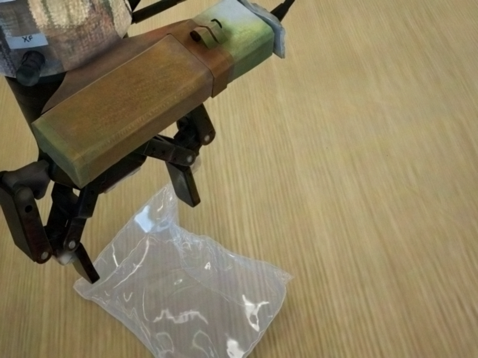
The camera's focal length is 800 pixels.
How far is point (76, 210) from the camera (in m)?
0.500
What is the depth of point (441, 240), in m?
0.616
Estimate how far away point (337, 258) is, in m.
0.626
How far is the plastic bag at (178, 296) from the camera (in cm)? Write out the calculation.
Actual size ≈ 9.2 cm
Opposite edges: (142, 342), (220, 244)
Size in the image = √((220 - 142)² + (342 - 244)²) = 125 px
Depth = focal length × actual size / size in the image = 800 × 9.2 / 125 = 58.9 cm
